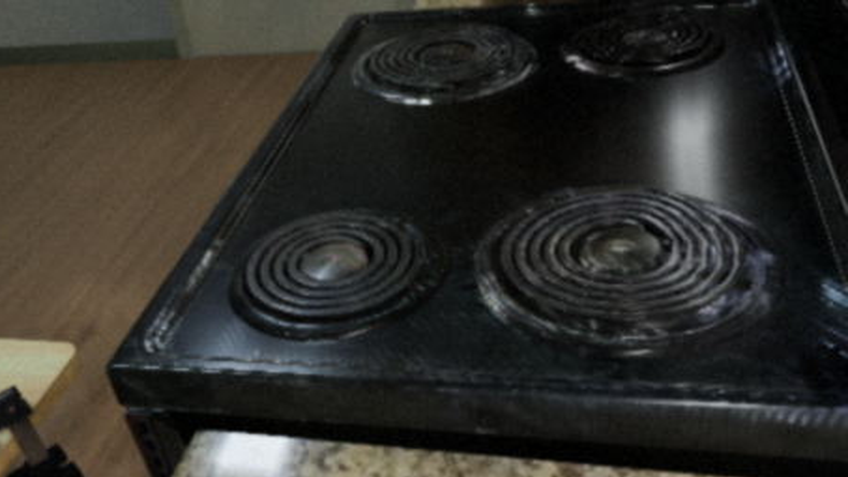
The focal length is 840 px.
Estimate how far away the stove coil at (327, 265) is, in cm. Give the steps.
Physical size ≈ 14.9 cm
Endpoints: (247, 265), (420, 265)
Size in the image = 420 - 247 = 173 px
Depth = focal length × physical size / size in the image = 840 × 14.9 / 173 = 72.3 cm
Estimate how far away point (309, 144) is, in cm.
91.9
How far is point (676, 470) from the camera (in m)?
0.57
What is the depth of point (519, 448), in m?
0.60
